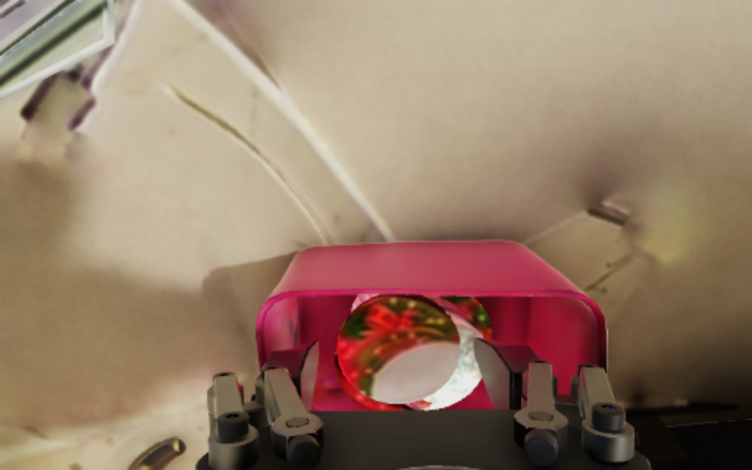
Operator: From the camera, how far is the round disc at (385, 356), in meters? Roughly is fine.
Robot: 0.24 m
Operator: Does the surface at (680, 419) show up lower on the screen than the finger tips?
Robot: yes
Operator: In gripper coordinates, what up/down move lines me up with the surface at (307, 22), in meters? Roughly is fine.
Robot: up by 0.13 m
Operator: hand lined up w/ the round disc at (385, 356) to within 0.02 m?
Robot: yes
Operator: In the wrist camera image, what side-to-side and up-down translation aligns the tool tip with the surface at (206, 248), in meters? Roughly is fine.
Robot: left by 0.09 m, up by 0.04 m
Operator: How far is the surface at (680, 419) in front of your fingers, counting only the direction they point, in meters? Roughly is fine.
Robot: 0.05 m
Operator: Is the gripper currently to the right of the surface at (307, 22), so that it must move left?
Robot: yes
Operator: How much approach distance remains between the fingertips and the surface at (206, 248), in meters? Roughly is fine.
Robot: 0.03 m
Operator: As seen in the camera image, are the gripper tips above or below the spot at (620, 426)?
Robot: above
